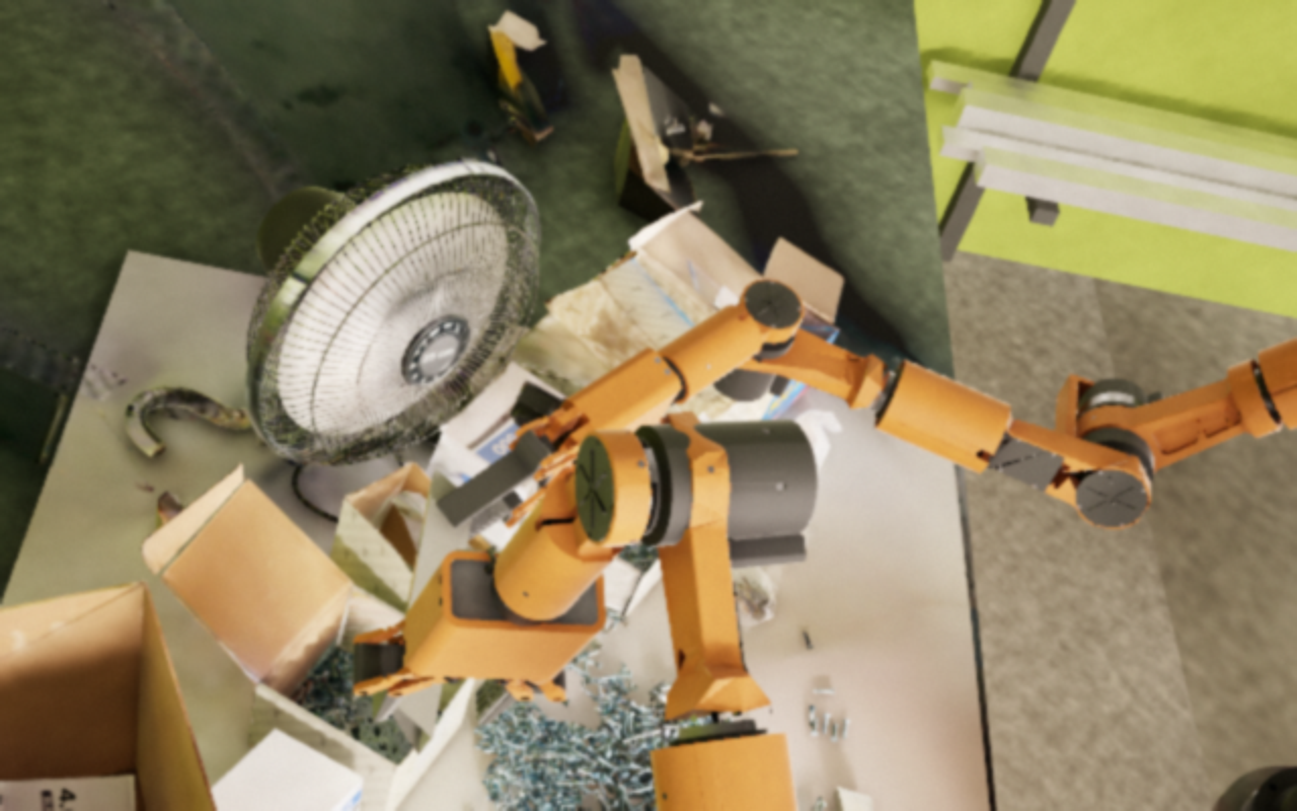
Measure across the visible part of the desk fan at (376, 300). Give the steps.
Actual span: about 29.4 cm
Edges: (269, 448), (478, 162)
Apparent span = sqrt((478 - 269)^2 + (448 - 162)^2) = 354 px
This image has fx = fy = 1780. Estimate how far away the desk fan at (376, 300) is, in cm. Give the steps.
Depth = focal length * actual span / apparent span = 1780 * 29.4 / 354 = 147.8 cm
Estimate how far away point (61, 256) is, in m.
1.77
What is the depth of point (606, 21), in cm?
228.0
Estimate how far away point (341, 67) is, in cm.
208.5
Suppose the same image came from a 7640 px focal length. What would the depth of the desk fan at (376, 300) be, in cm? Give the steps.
Depth = focal length * actual span / apparent span = 7640 * 29.4 / 354 = 634.5 cm
